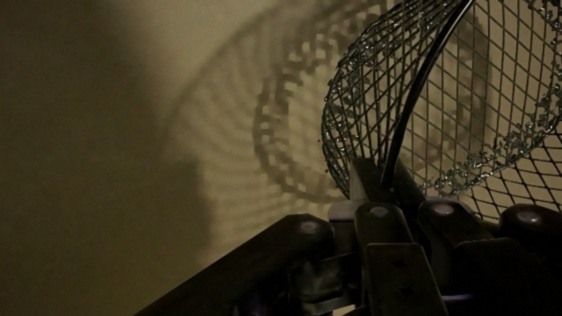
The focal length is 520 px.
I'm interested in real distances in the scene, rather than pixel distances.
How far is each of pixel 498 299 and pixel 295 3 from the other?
0.24m

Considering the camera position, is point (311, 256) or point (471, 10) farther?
point (471, 10)

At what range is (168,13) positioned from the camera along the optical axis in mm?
290

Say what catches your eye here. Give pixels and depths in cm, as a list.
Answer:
- black mesh basket (400, 119): 14.5 cm

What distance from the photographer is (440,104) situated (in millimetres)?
343

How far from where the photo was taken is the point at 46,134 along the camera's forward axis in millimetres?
298

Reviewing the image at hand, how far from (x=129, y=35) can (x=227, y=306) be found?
228mm

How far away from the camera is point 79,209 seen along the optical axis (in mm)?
317

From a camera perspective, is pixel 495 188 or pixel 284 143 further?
pixel 495 188

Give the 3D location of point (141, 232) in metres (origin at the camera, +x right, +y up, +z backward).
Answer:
(-0.088, -0.047, -0.331)

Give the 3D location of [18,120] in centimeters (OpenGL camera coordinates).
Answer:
(-14.7, 2.1, -29.3)

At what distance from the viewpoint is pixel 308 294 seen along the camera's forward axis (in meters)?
0.13

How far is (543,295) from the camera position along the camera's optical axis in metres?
0.09

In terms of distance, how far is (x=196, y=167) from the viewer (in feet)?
1.06

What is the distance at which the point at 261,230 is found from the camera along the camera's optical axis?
34.8 cm

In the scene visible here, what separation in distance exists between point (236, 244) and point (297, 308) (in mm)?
225

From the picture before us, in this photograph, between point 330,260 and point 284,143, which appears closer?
point 330,260

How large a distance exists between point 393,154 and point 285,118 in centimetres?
18.2
